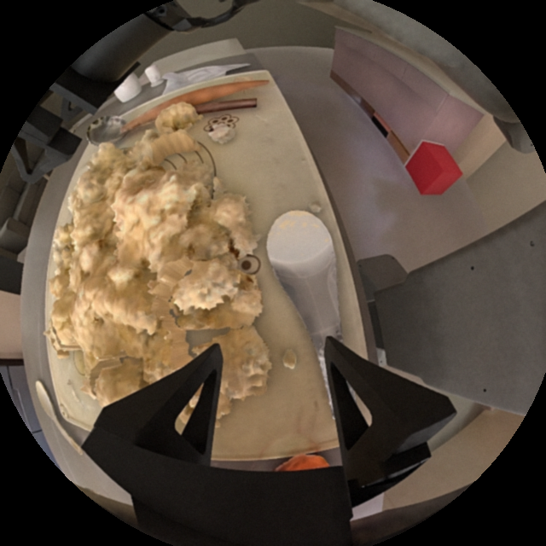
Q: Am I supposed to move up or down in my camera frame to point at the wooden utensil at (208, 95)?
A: Up
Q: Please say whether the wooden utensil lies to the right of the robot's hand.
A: No
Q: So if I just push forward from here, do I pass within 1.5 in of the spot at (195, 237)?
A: No
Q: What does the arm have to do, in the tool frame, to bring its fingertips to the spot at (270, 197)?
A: Left: 0.1 in, then up: 3.1 in, then forward: 5.8 in
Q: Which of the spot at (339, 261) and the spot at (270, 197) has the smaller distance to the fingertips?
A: The spot at (339, 261)
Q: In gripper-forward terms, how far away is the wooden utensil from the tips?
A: 10.9 in
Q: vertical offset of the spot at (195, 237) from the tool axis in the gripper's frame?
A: Up: 1.7 in
